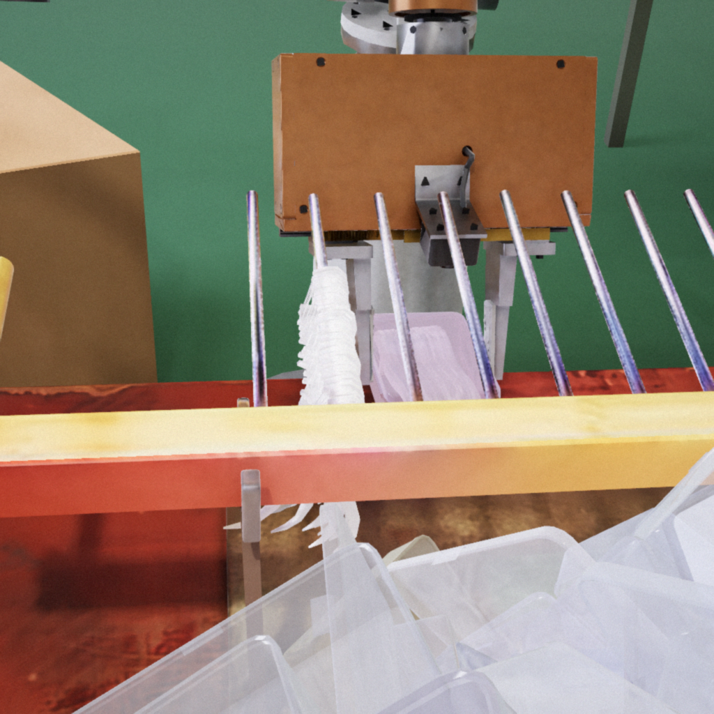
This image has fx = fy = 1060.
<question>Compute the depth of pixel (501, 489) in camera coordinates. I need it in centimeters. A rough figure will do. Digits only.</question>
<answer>37</answer>
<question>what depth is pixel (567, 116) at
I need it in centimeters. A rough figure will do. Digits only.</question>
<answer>52</answer>
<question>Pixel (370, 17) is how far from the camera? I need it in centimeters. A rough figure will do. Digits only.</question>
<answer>95</answer>
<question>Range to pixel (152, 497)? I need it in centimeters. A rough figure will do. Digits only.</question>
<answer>35</answer>
